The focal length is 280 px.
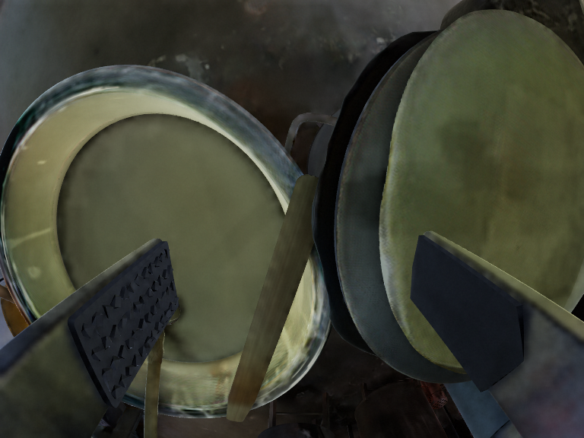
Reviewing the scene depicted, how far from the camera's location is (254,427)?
1353 mm

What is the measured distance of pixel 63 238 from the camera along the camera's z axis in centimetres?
42.2

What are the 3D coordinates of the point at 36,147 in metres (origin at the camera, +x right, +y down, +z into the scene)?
(-0.375, -0.104, 0.278)

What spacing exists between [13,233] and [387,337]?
1.886 ft

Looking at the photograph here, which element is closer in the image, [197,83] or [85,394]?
[85,394]

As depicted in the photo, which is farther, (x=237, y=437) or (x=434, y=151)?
(x=237, y=437)

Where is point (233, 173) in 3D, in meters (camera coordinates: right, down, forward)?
(-0.085, -0.066, 0.397)

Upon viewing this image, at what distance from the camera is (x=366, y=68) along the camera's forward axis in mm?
209

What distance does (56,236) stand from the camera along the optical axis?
42.0 centimetres

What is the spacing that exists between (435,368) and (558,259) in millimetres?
183

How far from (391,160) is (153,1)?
120.1 centimetres

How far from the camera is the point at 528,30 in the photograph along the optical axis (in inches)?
6.31

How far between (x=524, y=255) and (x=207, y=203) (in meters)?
0.410

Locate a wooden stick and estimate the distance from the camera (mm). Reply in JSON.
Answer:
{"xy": [266, 317], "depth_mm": 323}

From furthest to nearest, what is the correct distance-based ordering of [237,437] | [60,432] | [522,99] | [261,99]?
1. [237,437]
2. [261,99]
3. [522,99]
4. [60,432]

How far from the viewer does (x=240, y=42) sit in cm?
84.9

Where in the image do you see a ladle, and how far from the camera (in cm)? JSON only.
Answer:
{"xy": [153, 359], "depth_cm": 41.8}

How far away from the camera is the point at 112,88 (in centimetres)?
23.8

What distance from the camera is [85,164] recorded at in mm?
387
